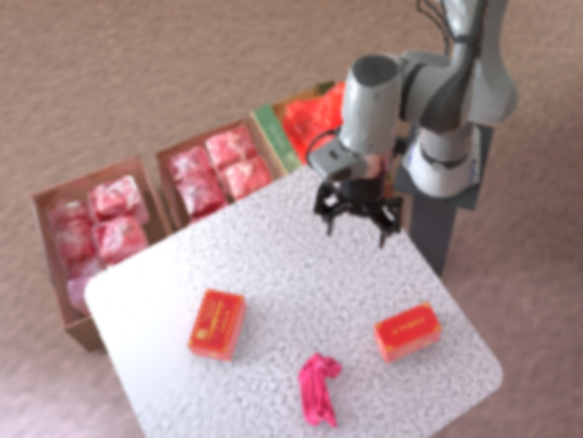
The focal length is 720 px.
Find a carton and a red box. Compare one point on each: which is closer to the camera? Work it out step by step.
Carton: at (77, 331), depth ~ 192.4 cm
Red box: at (220, 337), depth ~ 143.6 cm
Comparison: 143.6 < 192.4
Closer to the camera: red box
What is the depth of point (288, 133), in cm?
221.5
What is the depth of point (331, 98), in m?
2.21
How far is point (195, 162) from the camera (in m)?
2.17
